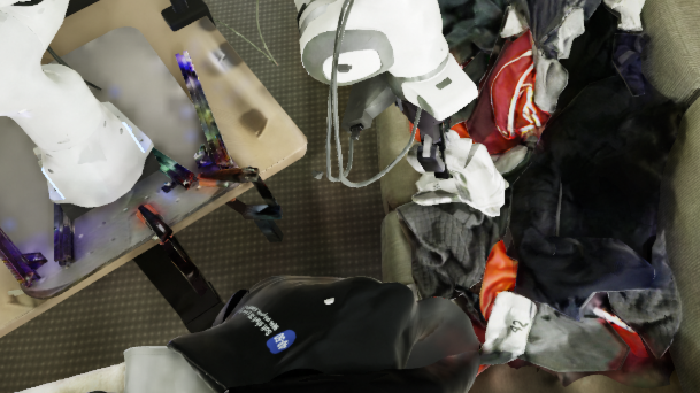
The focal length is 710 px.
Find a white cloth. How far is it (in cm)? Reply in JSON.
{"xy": [512, 325], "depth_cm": 133.8}
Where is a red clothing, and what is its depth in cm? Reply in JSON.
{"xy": [504, 115], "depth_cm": 155.2}
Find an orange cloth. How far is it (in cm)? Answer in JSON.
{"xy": [502, 280], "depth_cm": 137.8}
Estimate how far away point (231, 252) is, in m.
2.155
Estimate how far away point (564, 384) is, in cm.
136.7
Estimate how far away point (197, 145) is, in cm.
129.3
